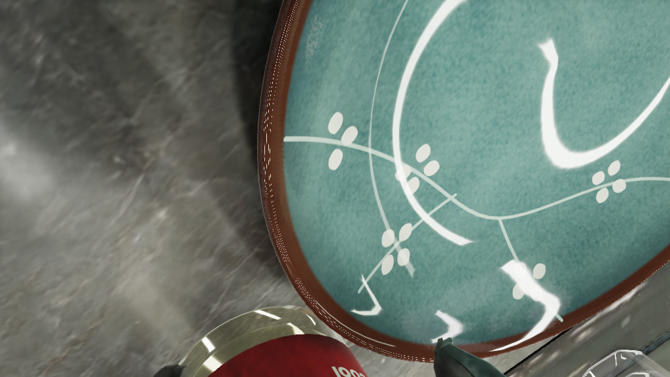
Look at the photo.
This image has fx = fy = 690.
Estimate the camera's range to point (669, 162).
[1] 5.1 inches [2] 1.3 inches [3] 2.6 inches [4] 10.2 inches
4
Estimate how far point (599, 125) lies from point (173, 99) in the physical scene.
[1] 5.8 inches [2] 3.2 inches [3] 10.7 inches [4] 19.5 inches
1
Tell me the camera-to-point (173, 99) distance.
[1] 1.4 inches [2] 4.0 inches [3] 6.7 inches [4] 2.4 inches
3
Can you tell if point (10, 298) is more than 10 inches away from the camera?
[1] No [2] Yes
1
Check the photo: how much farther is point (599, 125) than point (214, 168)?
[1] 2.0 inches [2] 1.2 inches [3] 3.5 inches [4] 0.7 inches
1
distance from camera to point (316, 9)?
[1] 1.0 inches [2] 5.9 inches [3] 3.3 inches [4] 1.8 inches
2
